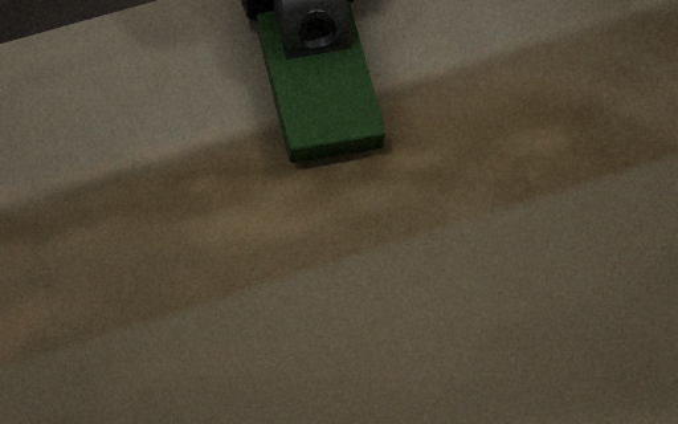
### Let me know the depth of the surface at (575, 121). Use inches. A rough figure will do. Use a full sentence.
The picture puts the surface at (575, 121) at a depth of 16 in.

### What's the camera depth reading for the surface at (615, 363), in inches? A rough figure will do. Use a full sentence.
Seen from the camera, the surface at (615, 363) lies at a depth of 15 in.

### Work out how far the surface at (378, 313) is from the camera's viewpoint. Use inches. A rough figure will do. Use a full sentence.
The surface at (378, 313) lies at roughly 15 in from the camera.

